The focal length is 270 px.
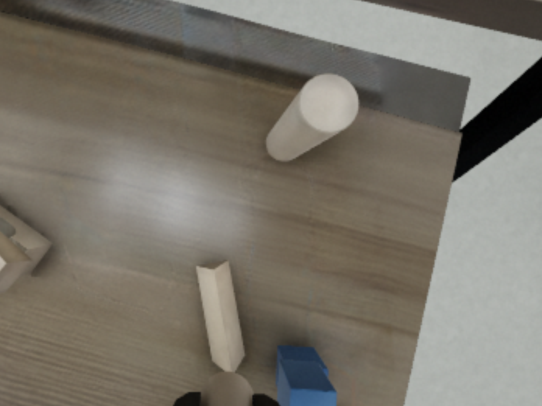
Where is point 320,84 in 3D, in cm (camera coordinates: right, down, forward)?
(2.2, -5.8, 13.4)

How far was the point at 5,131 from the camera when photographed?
0.584 ft

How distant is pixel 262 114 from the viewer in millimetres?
221

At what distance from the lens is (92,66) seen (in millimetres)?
192

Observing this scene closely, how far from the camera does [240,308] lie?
0.218m

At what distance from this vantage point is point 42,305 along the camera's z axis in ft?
0.610

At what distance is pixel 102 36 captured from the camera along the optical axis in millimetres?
196

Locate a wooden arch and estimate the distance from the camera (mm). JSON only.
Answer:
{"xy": [35, 240], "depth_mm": 173}

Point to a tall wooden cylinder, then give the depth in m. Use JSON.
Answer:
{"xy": [306, 123], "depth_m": 0.134}

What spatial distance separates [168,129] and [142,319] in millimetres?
153

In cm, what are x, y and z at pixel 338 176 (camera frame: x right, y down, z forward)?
(5.2, -2.3, 23.4)

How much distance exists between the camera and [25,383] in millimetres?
184

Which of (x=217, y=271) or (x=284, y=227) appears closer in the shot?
(x=217, y=271)

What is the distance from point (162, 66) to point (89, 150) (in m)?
0.091

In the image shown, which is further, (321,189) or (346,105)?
(321,189)

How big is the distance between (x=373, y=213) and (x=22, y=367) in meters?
0.303

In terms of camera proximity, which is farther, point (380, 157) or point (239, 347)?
point (380, 157)

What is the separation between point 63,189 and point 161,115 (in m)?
0.098

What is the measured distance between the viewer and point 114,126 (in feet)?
0.642
